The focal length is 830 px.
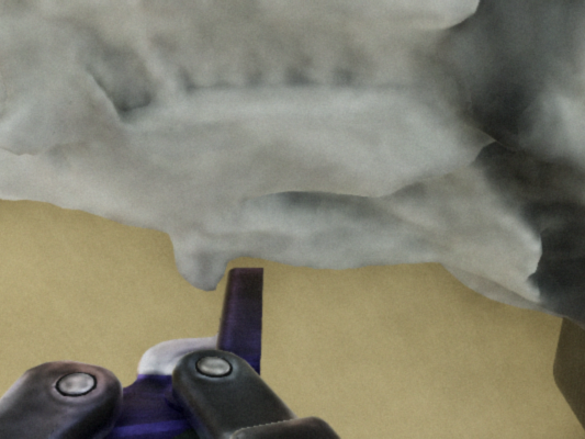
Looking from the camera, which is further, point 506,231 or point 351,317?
point 351,317

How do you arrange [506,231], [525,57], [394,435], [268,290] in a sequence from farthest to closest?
[394,435]
[268,290]
[506,231]
[525,57]

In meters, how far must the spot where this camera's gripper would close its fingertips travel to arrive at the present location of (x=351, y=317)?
0.03

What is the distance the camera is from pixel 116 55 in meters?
0.11

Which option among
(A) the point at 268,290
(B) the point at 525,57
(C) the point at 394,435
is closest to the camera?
(B) the point at 525,57

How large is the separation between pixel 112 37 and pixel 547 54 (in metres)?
0.05

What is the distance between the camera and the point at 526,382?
215 mm

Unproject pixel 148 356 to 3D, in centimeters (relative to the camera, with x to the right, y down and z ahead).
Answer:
(-2.3, 2.2, 13.2)

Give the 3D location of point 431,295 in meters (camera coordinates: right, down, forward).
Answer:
(0.033, 0.018, 0.198)

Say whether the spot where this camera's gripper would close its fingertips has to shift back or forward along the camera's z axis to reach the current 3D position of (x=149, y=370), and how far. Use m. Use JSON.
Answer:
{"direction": "back", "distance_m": 0.042}

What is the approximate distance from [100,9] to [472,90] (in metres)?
0.05

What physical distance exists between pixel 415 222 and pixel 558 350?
5.6 cm

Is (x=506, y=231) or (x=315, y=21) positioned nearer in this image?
(x=315, y=21)

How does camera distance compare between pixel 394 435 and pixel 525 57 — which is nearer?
pixel 525 57

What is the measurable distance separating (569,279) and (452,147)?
4.6 cm

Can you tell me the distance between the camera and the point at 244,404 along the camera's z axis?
110 mm

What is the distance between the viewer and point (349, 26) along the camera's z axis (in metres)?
0.10

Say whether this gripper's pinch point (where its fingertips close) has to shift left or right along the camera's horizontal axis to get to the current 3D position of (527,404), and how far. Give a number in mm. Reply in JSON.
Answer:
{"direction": "right", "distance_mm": 38}

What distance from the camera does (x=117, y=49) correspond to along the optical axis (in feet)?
0.36

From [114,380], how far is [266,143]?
0.04 metres

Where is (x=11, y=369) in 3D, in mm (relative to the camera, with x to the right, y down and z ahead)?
(-72, 38, 214)

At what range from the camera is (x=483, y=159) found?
0.12 meters

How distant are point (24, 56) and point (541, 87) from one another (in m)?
0.07

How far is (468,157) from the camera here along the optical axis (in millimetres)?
109

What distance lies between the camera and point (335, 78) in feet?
0.36

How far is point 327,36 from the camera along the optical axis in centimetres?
10.5

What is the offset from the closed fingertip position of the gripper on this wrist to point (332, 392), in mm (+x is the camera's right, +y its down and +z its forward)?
(-14, 27, 47)
